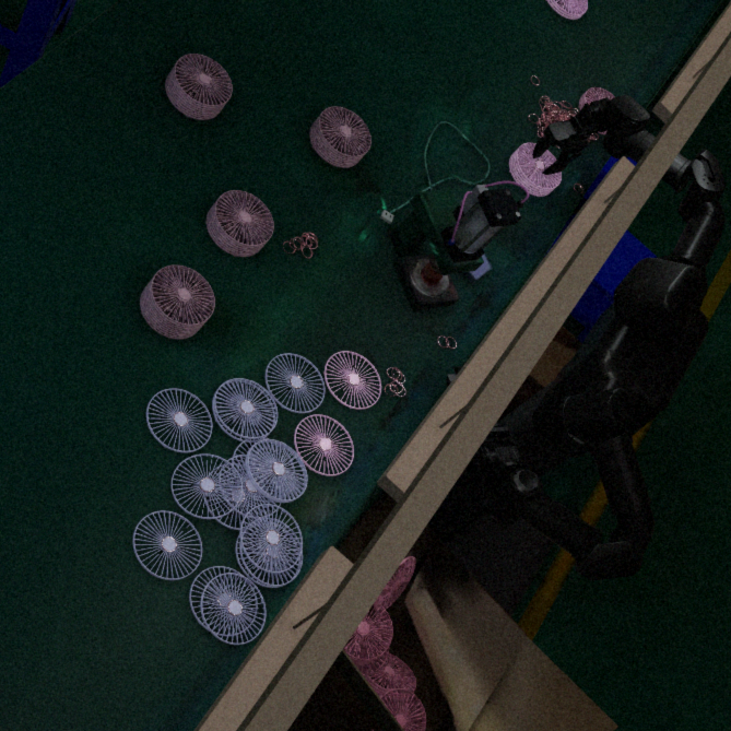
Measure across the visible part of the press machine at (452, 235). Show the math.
Physical size ~ 21.2 cm
Opposite edges: (410, 204), (484, 260)
Size in the image = sqrt((484 - 410)**2 + (260 - 204)**2) = 93 px
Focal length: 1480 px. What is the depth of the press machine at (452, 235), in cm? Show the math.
Distance = focal length * physical size / size in the image = 1480 * 21.2 / 93 = 337.4 cm
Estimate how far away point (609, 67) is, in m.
4.247
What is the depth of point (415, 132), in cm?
371.2
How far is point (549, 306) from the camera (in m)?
2.155
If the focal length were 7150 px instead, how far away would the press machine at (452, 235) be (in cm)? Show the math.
Distance = focal length * physical size / size in the image = 7150 * 21.2 / 93 = 1629.9 cm
